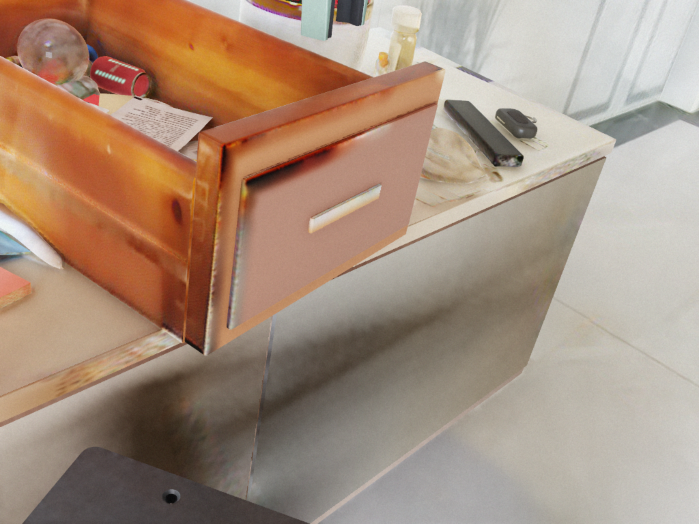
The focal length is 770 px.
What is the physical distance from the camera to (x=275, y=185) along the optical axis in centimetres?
45.9

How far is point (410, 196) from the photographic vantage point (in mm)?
625

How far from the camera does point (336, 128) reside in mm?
496

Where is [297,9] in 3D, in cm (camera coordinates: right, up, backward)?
(-5.1, 24.8, -75.5)

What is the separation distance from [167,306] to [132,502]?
12.9 centimetres

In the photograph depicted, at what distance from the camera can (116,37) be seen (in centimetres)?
77.5

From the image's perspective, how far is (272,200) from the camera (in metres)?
0.463

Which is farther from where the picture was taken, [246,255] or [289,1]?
[289,1]

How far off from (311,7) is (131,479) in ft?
1.229

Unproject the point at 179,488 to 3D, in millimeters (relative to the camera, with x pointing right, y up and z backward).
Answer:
(-95, -126, -427)

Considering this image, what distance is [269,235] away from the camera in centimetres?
47.9

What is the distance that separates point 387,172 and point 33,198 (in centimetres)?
25.5

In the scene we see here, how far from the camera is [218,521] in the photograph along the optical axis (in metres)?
0.414

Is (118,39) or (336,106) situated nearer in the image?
(336,106)

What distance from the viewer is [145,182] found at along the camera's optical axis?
0.463 m

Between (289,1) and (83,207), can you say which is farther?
(289,1)

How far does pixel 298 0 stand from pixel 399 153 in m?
0.286
